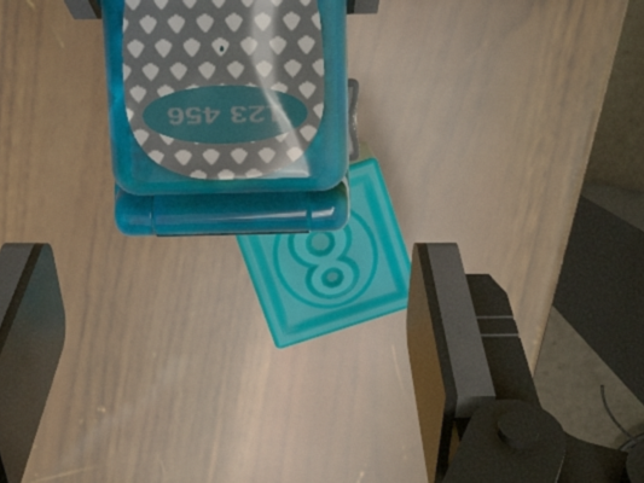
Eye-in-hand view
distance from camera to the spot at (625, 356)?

0.89 m

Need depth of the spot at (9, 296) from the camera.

0.14 m

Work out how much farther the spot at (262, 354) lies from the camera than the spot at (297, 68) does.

0.20 m

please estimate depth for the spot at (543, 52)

0.36 m

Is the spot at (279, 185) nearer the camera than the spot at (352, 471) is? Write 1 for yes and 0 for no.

1

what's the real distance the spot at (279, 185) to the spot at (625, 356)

0.77 m

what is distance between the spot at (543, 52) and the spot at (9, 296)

0.27 m

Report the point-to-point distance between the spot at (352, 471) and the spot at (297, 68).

0.25 m

